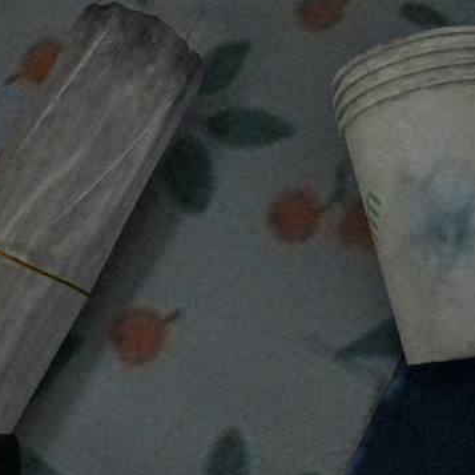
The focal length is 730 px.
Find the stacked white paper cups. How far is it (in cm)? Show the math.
Pixel: (451, 233)
Edge pixels: (426, 30), (471, 357)
Size in the image = sqrt((471 - 426)^2 + (357 - 30)^2) = 330 px
Actual size: about 10.5 cm
Depth = focal length * actual size / size in the image = 730 * 10.5 / 330 = 23.2 cm
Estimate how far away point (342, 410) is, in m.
0.261
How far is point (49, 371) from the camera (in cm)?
27.3
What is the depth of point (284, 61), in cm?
32.0
